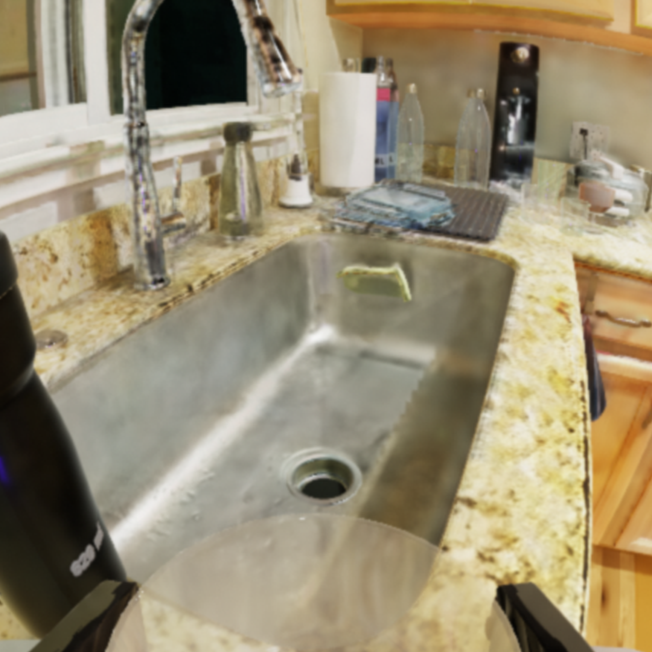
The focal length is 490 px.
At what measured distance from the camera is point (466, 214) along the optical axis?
0.949m

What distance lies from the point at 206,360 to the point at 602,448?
3.012ft

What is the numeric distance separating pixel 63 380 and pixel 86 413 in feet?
0.175

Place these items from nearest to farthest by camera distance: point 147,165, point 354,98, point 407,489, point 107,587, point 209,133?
point 107,587, point 147,165, point 407,489, point 209,133, point 354,98

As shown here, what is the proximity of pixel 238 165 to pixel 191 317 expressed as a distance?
0.299 metres

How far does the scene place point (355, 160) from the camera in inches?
43.97

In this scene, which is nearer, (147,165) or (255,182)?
(147,165)

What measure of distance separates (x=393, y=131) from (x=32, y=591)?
4.570ft

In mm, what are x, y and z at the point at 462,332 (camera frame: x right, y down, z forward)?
(253, 11, 891)

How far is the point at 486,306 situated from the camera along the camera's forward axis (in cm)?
85.0

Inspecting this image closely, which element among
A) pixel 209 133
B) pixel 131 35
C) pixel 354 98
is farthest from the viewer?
pixel 354 98

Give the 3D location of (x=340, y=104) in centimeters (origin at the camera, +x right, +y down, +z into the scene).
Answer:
(3.2, -51.0, 105.7)

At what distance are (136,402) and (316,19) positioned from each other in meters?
1.046

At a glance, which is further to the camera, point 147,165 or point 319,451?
point 319,451

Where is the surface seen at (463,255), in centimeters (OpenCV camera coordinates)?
(24.3, -12.6, 84.2)

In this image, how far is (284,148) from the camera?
1.105 metres

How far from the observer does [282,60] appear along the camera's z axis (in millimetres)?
404

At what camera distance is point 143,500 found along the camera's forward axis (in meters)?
0.582

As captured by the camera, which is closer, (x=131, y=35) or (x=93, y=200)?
(x=131, y=35)

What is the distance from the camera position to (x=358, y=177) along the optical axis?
113.8 centimetres

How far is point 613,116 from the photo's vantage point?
1.176 m

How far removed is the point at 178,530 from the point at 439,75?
1390 mm

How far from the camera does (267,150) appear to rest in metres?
1.041
